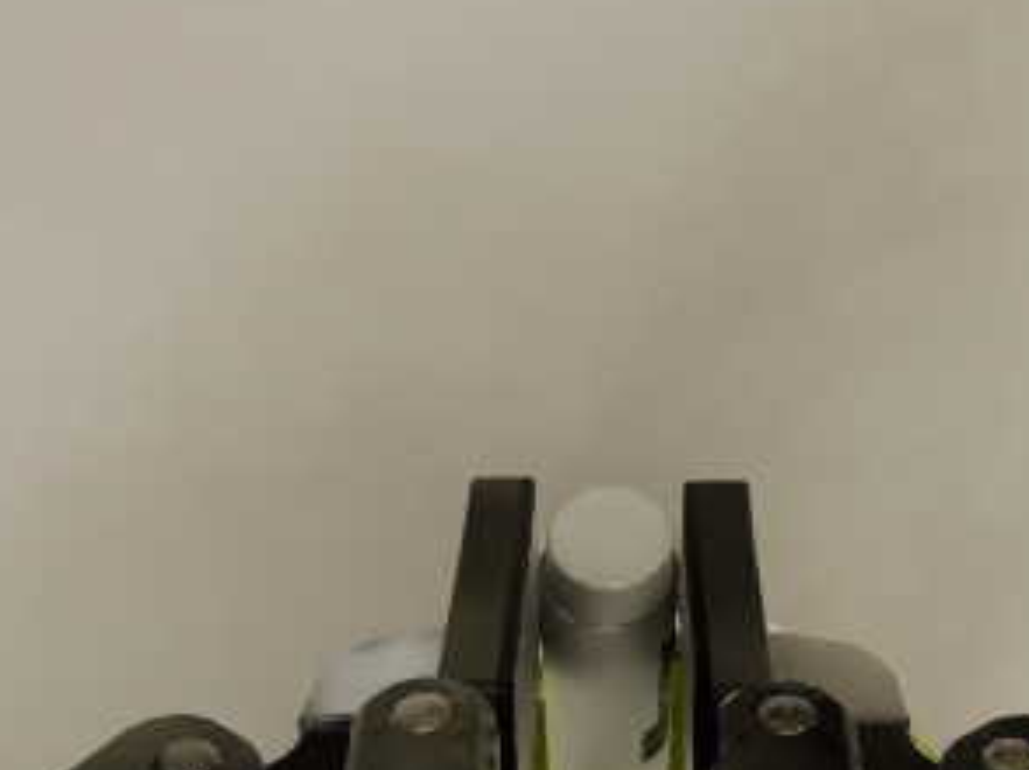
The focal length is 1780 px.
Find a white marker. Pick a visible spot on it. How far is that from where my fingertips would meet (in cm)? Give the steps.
Where the fingertips would meet: pixel (609, 560), depth ≈ 19.3 cm
White marker: pixel (603, 673), depth ≈ 18.4 cm
Ahead = object depth − fingertip depth = 18.4 − 19.3 = -0.9 cm
Right of the fingertips ≈ 0.0 cm
Down from the fingertips ≈ 1.1 cm
Straight-line distance = √(ahead² + right² + down²) = √((-0.9)² + 0.0² + 1.1²) = 1.4 cm
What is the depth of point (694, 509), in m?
0.183
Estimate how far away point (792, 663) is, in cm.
16.4
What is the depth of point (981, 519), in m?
0.321
